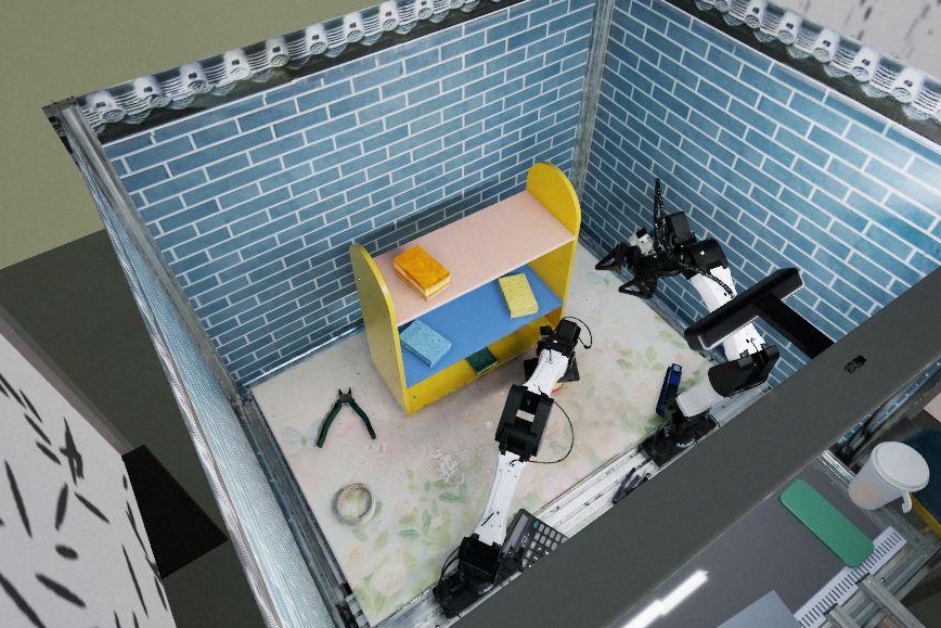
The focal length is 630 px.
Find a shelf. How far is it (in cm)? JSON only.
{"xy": [548, 250], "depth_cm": 149.2}
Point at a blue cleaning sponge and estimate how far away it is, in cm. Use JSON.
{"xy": [430, 343], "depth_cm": 160.7}
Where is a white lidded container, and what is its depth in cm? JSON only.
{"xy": [875, 495], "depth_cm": 141.1}
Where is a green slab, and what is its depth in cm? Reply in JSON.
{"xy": [811, 516], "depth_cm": 145.8}
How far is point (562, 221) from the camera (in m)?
1.541
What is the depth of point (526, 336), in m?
1.806
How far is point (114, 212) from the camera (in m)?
1.182
